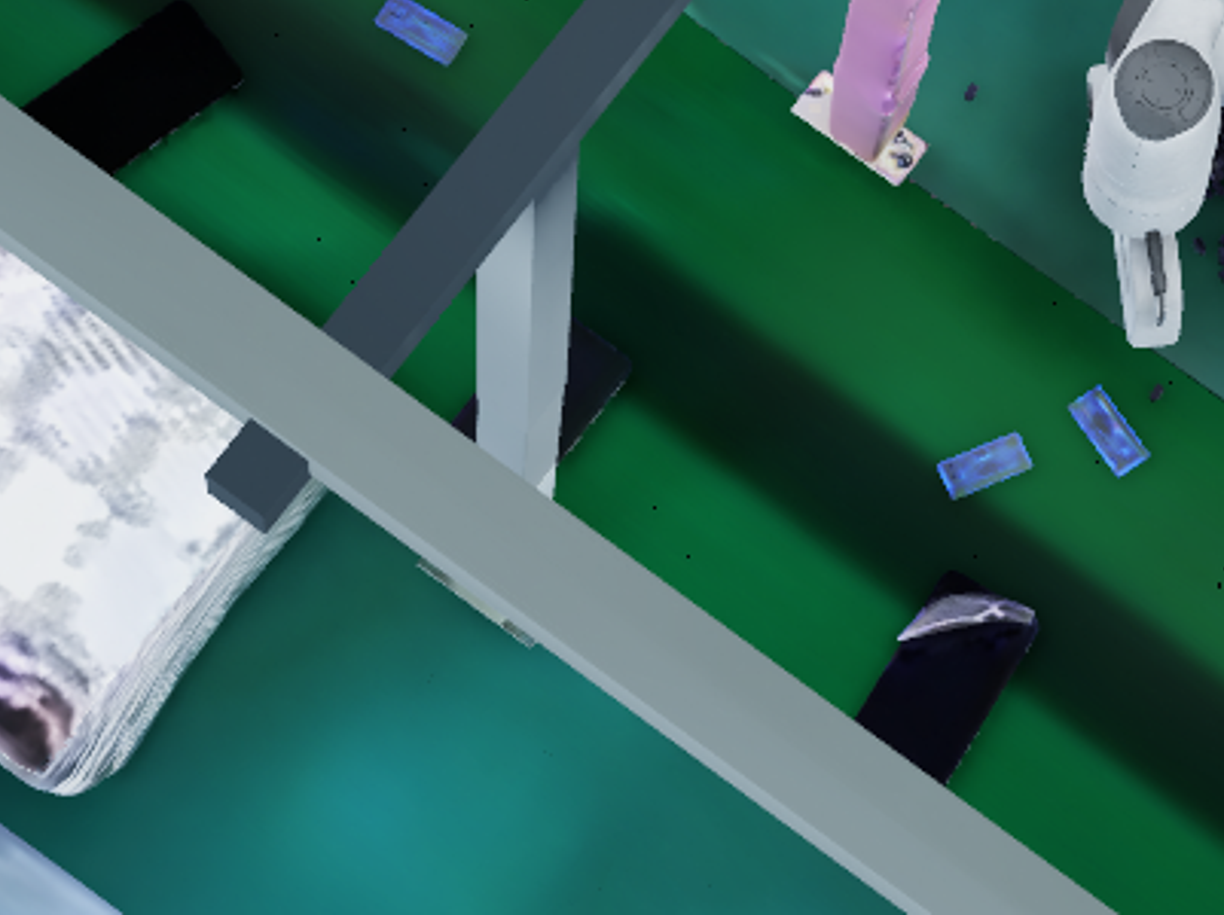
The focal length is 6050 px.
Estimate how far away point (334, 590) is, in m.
4.33
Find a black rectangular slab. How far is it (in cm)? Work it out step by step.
Location: (932, 733)
Opposite edges: (900, 645), (994, 702)
Size in pixels = sqrt((994 - 900)^2 + (702 - 645)^2) = 110 px
True size ≈ 7.9 cm
Distance = focal length * true size / size in pixels = 6050 * 7.9 / 110 = 434.5 cm
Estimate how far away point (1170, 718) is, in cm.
436.2
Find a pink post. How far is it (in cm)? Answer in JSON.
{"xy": [847, 111], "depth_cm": 437.9}
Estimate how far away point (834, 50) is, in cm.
448.0
